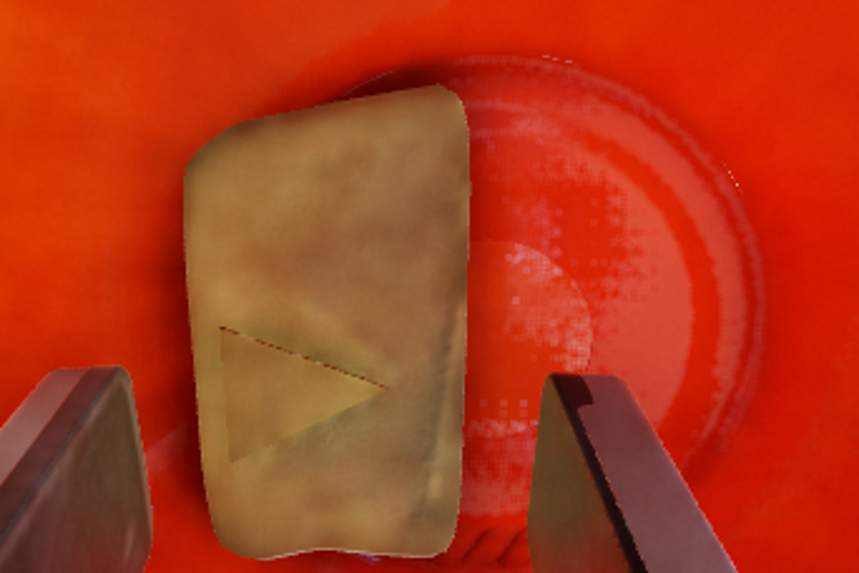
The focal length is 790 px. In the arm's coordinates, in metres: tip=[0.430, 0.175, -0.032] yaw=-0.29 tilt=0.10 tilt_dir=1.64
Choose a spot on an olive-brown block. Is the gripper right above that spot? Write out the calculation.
Olive-brown block: pixel (295, 229)
Where the gripper would land: (355, 345)
Error right in the image ≈ -0.008 m
Error up in the image ≈ 0.015 m
Image right, in the arm's axes = (cos(yaw), sin(yaw)) = (cos(-0.29), sin(-0.29)) = (0.958, -0.286)
Image up, in the arm's axes = (-sin(yaw), cos(yaw)) = (0.286, 0.958)
Move = error right · image right + error up · image up = -0.008 · (0.958, -0.286) + 0.015 · (0.286, 0.958) = (-0.003, 0.017) m
New position = tip + move = (0.430, 0.175) + (-0.003, 0.017) = (0.427, 0.192) m
Distance to move = √((-0.003)² + 0.017²) = 0.017 m
Lined up (within 0.02 m)? 0.017 < 0.02, so yes
